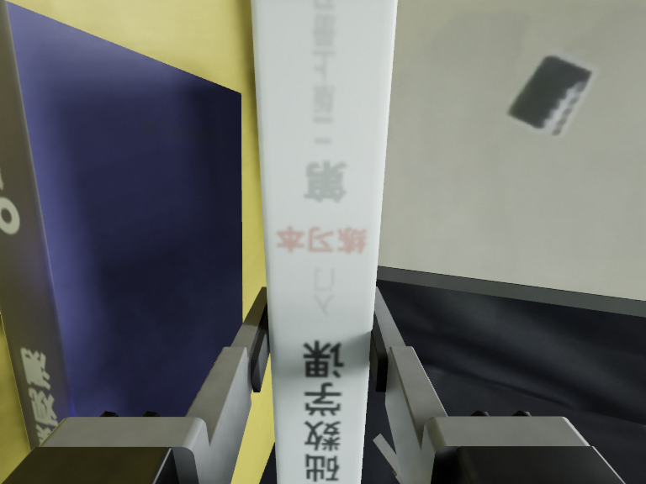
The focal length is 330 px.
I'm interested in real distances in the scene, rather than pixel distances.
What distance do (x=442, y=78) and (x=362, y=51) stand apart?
0.212m

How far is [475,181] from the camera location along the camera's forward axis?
28.9cm

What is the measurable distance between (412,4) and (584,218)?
0.227m

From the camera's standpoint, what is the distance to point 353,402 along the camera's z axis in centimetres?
11.9

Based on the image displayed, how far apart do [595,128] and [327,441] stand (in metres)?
0.289

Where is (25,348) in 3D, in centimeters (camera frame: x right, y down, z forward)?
(-12.8, 4.6, 14.0)

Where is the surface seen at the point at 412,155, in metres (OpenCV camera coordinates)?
(0.080, -0.078, 0.292)

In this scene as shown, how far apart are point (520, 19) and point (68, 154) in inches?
11.15

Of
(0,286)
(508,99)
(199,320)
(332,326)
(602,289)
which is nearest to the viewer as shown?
(332,326)

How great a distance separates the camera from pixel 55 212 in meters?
0.125

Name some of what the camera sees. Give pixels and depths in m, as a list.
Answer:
- white book [320, 98]: 0.083 m

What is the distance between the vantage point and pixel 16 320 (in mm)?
137

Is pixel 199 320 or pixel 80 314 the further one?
pixel 199 320

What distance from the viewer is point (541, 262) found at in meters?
0.312

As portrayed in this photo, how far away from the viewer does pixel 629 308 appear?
313mm

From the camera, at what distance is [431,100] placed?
266 millimetres

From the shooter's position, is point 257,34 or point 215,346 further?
point 215,346

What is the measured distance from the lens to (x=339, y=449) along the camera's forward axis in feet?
0.415
